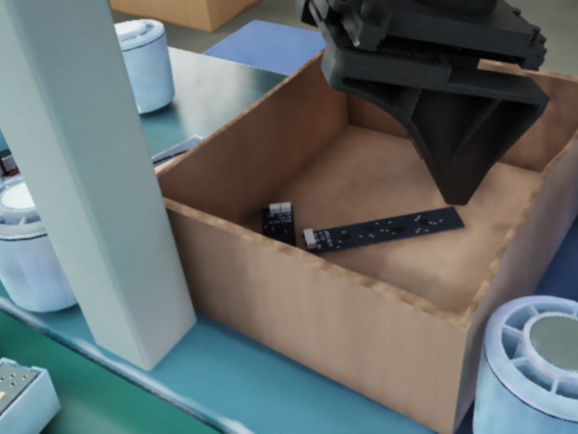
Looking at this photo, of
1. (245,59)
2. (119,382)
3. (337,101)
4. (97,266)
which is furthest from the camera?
(245,59)

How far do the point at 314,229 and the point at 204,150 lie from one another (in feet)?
0.283

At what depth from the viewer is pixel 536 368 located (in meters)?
0.228

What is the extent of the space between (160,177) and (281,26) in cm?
113.3

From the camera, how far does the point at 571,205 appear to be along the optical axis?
0.352 metres

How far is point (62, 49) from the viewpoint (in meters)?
0.222

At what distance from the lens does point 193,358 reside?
1.066 ft

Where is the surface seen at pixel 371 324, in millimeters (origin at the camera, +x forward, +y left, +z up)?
(260, -34, -44)

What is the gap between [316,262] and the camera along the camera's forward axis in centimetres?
26.0

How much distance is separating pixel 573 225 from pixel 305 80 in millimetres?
184

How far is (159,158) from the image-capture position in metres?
0.414

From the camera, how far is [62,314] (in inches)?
14.03

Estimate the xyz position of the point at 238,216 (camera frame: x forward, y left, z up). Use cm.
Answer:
(38.8, 3.0, 0.0)

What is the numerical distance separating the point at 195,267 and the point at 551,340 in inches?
6.61

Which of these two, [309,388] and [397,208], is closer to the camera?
[309,388]

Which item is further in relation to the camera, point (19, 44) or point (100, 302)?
point (100, 302)

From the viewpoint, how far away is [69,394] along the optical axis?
0.319m
